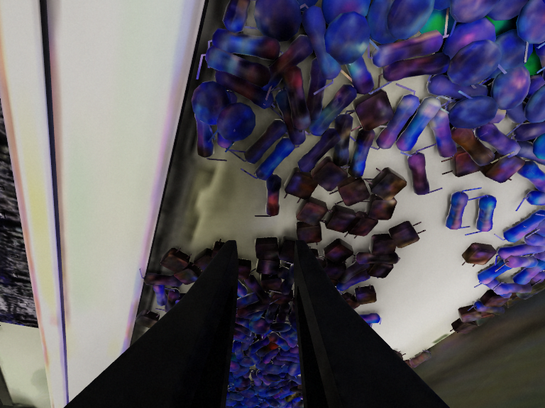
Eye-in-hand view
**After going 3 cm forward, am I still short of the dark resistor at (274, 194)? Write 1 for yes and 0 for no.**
0

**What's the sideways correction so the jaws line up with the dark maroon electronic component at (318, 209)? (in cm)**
right 2

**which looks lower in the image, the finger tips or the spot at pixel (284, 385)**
the spot at pixel (284, 385)

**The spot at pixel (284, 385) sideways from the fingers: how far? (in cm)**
right 1

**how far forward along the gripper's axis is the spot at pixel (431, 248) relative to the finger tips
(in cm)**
2

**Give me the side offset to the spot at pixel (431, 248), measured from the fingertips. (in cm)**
right 7

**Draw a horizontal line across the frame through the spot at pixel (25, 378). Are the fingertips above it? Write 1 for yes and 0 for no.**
1

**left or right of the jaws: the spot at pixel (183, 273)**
left

